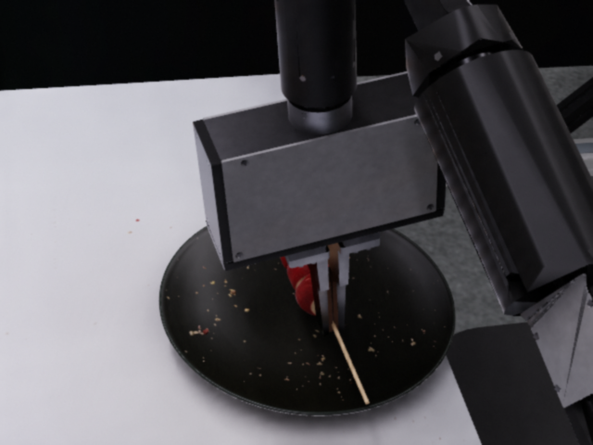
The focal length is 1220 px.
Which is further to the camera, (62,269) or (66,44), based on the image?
(66,44)

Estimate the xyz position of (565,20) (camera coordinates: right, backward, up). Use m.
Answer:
(0.492, -2.237, 0.369)

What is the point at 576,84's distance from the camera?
89.87 inches

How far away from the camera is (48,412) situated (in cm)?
79.8

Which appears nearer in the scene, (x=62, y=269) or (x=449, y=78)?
(x=449, y=78)

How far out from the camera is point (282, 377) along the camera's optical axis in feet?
2.69

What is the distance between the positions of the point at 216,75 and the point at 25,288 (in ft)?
4.32

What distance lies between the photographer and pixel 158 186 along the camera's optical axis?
0.98m

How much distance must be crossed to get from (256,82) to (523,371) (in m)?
0.42

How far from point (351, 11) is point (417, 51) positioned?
0.254 feet

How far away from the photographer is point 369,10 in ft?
7.01

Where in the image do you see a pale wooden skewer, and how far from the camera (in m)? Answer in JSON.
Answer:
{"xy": [361, 390], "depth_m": 0.773}

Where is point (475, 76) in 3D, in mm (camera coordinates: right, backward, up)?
(83, -563, 67)

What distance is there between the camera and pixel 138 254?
920 millimetres

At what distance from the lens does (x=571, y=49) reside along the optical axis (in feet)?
7.49

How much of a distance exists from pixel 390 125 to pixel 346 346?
21.0 cm

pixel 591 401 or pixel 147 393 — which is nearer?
pixel 591 401

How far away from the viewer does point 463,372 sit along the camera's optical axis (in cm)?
125.2
